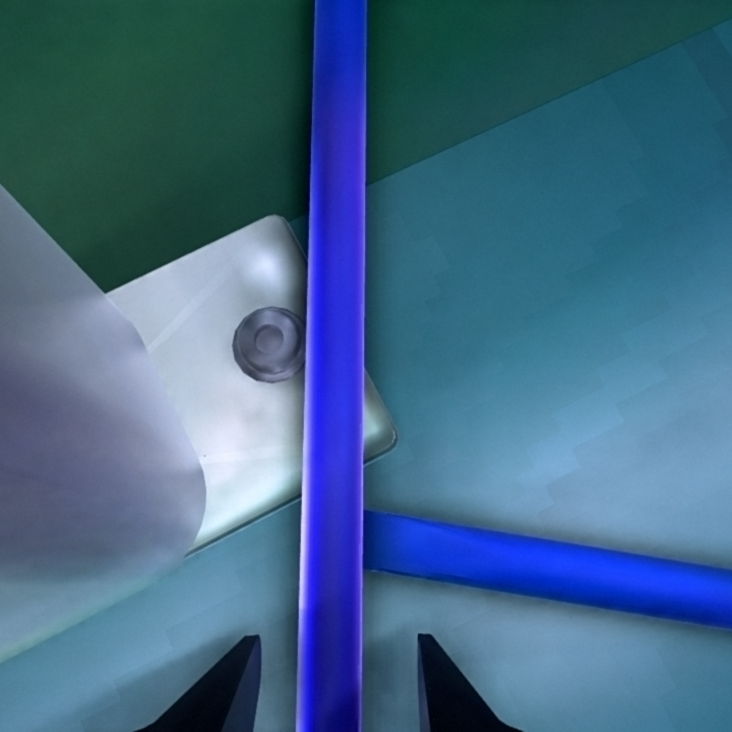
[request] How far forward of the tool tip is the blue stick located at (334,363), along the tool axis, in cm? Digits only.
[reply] 1.1
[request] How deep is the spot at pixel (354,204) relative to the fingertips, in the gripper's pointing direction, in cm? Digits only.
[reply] 2.4
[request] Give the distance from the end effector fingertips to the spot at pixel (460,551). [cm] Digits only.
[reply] 2.1
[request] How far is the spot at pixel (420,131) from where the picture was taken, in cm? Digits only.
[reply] 14.3
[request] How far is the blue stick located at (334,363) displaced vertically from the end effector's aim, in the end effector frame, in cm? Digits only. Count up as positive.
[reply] 3.7
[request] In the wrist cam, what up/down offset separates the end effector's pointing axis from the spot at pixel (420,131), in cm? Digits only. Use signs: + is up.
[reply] 6.9
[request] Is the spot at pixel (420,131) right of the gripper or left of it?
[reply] right
